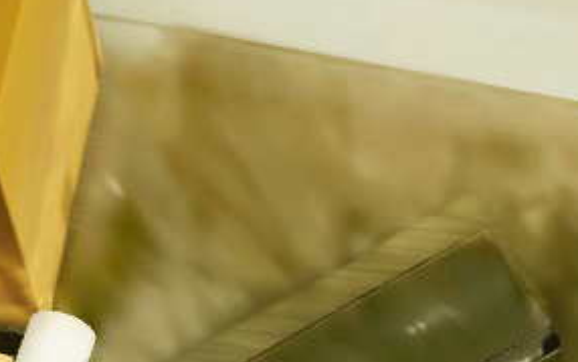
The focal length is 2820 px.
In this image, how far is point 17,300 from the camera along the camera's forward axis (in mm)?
2716

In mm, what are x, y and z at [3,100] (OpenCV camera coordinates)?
(-253, -72, 2497)

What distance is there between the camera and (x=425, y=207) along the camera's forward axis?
2822 mm

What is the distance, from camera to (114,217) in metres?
2.824

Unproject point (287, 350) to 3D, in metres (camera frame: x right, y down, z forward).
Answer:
(-0.001, 0.163, 2.711)

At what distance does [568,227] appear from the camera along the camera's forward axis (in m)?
2.808

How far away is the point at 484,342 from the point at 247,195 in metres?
0.296

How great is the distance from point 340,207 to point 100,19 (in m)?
0.337

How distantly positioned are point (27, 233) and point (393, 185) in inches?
15.90

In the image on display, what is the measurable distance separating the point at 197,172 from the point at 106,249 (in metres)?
0.125

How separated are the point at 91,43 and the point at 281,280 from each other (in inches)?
12.21

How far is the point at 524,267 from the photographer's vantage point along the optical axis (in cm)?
278.6

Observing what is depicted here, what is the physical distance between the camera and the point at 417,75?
9.512 feet

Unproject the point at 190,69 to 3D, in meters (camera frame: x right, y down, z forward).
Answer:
(-0.101, -0.115, 2.909)

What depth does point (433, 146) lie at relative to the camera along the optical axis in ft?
9.374

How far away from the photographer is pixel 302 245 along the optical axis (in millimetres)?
2803

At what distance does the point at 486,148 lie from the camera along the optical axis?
2.855 metres
